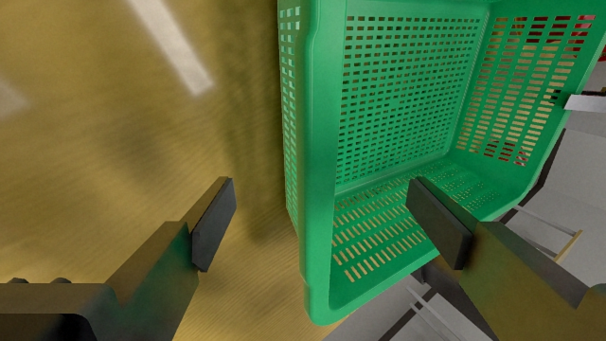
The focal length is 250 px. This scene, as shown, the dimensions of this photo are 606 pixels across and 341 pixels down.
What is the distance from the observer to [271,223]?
0.880ft

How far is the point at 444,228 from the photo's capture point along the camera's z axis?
0.088m

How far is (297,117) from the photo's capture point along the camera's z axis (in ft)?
0.366

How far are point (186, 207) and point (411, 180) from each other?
17.6 cm

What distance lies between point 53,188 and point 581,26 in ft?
1.706

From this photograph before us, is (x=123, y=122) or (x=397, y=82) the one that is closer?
(x=123, y=122)

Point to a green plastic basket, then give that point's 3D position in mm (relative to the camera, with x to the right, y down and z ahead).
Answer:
(322,27), at (7, -52, 92)

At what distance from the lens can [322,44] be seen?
95mm

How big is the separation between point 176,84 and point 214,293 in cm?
21.2

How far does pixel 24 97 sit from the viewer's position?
0.443ft

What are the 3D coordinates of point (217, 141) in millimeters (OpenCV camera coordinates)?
(-67, -23, 200)

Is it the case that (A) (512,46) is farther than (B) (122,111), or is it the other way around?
(A) (512,46)

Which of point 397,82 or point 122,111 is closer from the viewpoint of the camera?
point 122,111

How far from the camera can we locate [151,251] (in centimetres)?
6.3

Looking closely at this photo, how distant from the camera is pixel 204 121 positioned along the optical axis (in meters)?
0.188

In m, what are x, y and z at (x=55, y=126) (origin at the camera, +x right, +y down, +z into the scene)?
(-0.142, -0.025, 0.146)

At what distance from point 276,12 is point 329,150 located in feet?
0.408

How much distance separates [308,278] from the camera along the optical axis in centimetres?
15.3
